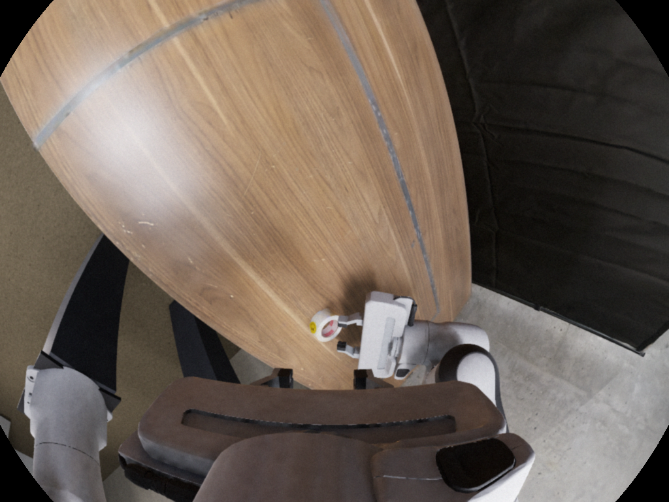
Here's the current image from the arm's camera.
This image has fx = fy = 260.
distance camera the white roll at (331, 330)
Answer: 53.6 cm
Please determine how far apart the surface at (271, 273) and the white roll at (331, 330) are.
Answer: 20.2 cm
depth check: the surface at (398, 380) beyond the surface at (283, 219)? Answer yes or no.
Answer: yes
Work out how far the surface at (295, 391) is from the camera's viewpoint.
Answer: 14.2 cm
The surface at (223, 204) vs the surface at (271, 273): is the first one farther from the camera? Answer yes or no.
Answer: no
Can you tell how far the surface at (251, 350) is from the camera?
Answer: 44.6 cm
